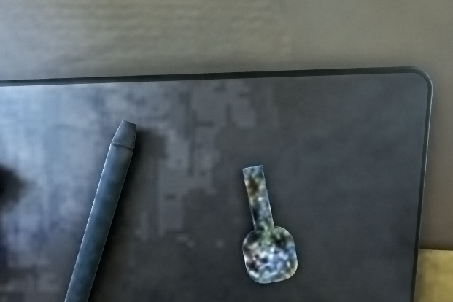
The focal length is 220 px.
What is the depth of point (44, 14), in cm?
10.8
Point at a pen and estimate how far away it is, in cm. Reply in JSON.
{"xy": [95, 246], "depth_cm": 9.2}
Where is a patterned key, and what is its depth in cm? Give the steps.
Pixel: (265, 267)
Edges: (252, 166), (275, 281)
Size in the image = √((275 − 252)² + (281 − 166)²) = 117 px
Actual size ≈ 5.3 cm
Distance from the camera = focal length × actual size / size in the image = 220 × 5.3 / 117 = 10.0 cm
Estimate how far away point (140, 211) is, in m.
0.099
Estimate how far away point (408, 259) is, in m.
0.099
